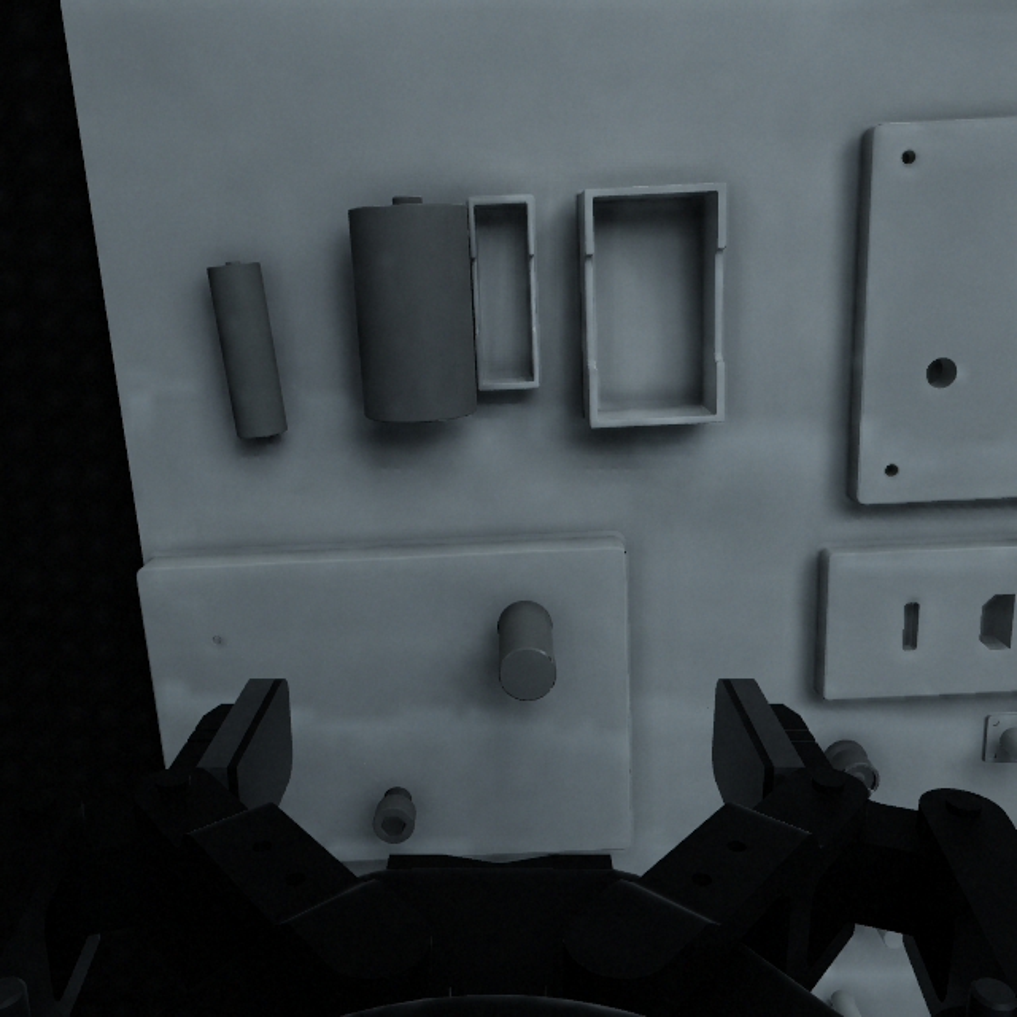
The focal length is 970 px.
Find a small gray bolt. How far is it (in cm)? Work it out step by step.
Position in the image: (393, 820)
Opposite edges: (394, 786), (394, 843)
Size in the image = 843 - 786 = 57 px
Physical size: about 1.9 cm
Distance = focal length * physical size / size in the image = 970 * 1.9 / 57 = 32.3 cm
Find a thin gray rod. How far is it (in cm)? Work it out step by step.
Position in the image: (251, 339)
Opposite edges: (232, 260), (264, 436)
Size in the image = sqrt((264 - 232)^2 + (436 - 260)^2) = 179 px
Physical size: about 5.0 cm
Distance = focal length * physical size / size in the image = 970 * 5.0 / 179 = 27.1 cm
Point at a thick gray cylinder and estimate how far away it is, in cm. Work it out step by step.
Position in the image: (407, 358)
Opposite edges: (406, 195), (422, 422)
Size in the image = sqrt((422 - 406)^2 + (422 - 195)^2) = 228 px
Physical size: about 6.2 cm
Distance = focal length * physical size / size in the image = 970 * 6.2 / 228 = 26.4 cm
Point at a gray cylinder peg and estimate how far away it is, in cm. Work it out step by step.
Position in the image: (528, 631)
Opposite edges: (498, 650), (554, 650)
Size in the image = 554 - 498 = 56 px
Physical size: about 1.6 cm
Distance = focal length * physical size / size in the image = 970 * 1.6 / 56 = 27.7 cm
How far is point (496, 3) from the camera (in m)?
0.270
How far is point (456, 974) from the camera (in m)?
0.112
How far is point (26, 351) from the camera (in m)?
0.300
